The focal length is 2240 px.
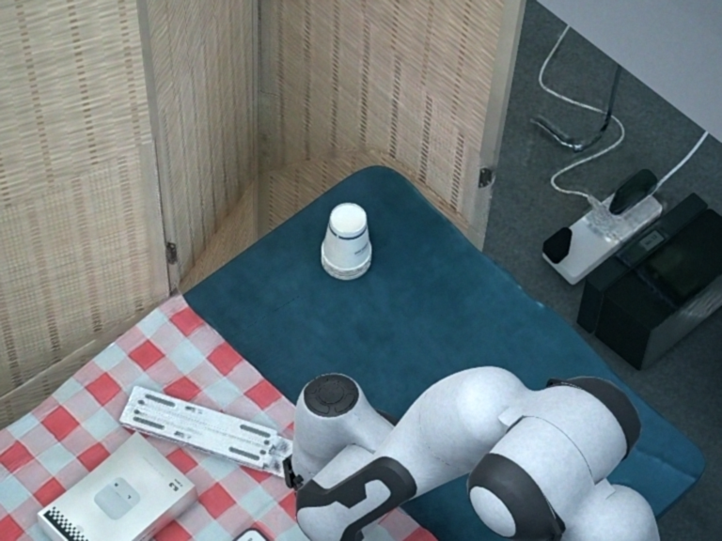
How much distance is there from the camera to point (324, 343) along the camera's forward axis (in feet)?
10.735

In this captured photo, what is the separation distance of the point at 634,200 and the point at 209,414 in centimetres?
134.0

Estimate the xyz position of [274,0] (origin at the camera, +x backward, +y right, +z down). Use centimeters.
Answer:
(-347.9, -13.4, -42.1)

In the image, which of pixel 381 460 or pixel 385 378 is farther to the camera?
pixel 385 378

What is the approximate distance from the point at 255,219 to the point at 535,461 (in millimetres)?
1586

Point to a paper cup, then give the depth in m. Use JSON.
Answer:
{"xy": [342, 251], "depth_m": 3.276}

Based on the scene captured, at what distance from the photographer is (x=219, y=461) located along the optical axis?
10.376ft

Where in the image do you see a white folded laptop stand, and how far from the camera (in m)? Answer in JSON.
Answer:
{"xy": [207, 425], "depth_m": 3.176}

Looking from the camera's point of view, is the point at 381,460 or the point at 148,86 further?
the point at 148,86

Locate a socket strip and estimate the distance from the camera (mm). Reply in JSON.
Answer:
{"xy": [606, 225], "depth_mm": 4251}

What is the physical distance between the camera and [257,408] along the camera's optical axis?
126.27 inches

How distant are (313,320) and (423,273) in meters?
0.184

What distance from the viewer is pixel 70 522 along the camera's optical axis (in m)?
3.056

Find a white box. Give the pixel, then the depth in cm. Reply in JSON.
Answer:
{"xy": [121, 497], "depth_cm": 307.8}

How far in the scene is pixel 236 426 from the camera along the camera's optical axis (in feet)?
10.419

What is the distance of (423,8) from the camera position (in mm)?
3186

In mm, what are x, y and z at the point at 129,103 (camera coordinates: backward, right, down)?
(-2886, -299, -215)

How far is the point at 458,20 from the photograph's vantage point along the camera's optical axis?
10.283ft

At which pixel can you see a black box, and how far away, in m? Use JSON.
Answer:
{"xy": [673, 261], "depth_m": 4.069}

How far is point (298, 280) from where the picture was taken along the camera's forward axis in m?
3.329

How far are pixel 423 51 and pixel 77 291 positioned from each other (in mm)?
610

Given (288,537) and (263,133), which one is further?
(263,133)
